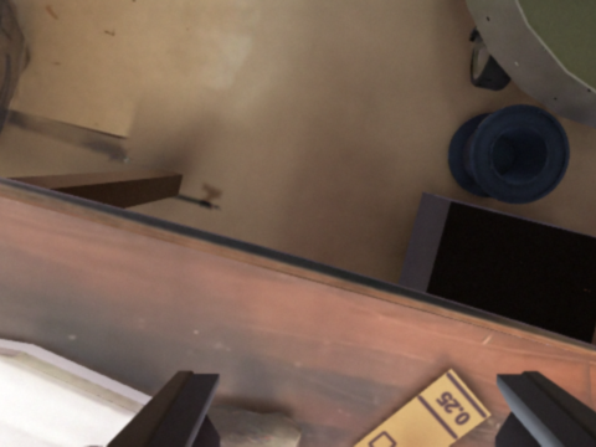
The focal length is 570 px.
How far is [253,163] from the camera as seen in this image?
3.421ft

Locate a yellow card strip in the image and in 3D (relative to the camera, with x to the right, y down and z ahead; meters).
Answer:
(437, 402), at (0.071, 0.092, 0.288)

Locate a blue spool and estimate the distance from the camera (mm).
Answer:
(508, 173), 992 mm

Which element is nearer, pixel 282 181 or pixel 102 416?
pixel 102 416

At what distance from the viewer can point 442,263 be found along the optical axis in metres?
0.805

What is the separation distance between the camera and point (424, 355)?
29.0cm

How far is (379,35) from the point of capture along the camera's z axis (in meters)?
1.006

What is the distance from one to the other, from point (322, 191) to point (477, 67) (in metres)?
0.343

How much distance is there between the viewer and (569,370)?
28.6 cm

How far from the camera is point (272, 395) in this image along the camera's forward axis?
0.296m

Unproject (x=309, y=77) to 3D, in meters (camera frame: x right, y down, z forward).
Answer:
(0.021, -0.262, 1.020)

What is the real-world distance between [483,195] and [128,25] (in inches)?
27.92

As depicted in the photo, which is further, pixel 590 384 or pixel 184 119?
pixel 184 119

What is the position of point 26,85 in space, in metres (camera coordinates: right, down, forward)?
(-0.494, -0.253, 1.048)

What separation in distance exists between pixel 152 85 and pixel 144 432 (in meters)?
0.988

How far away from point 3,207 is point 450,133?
2.806 ft

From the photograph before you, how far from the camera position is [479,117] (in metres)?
1.004

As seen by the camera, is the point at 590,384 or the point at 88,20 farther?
the point at 88,20

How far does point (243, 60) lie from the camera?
3.356 feet
